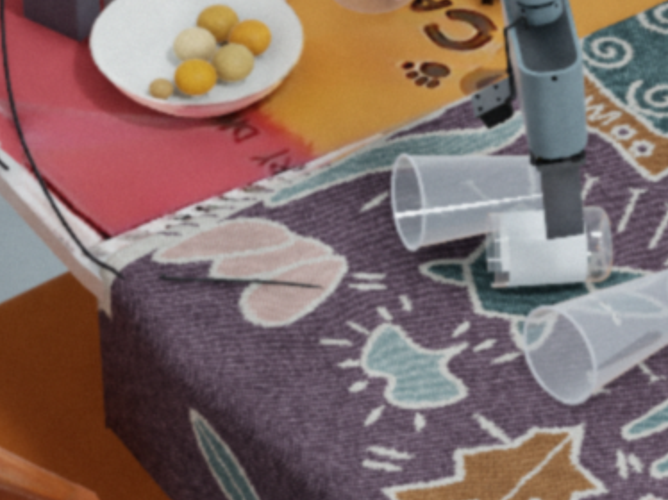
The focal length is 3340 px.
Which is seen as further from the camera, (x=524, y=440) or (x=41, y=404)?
(x=41, y=404)

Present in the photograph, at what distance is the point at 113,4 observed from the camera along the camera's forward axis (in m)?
2.958

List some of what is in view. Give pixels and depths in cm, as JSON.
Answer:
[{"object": "frosted clear cup", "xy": [565, 354], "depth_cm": 260.8}, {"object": "white label bottle", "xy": [517, 236], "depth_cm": 265.0}]

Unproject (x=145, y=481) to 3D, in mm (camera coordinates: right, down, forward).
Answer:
(-162, 198, 2868)

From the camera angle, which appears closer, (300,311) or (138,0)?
(300,311)

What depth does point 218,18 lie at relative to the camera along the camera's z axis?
2947 mm

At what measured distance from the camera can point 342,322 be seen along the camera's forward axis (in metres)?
2.645

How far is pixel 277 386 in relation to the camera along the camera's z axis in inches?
101.85

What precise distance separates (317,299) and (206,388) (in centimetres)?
12.8

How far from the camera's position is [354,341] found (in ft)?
8.611

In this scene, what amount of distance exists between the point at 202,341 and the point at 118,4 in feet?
1.471

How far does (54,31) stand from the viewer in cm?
298.7

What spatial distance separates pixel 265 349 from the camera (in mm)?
2622

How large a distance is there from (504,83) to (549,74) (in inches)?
4.55

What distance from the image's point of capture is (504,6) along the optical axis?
253.9cm

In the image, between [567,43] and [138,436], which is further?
[138,436]

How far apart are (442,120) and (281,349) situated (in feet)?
1.044

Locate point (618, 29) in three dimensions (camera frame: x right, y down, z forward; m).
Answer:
(0.252, -0.195, 2.956)
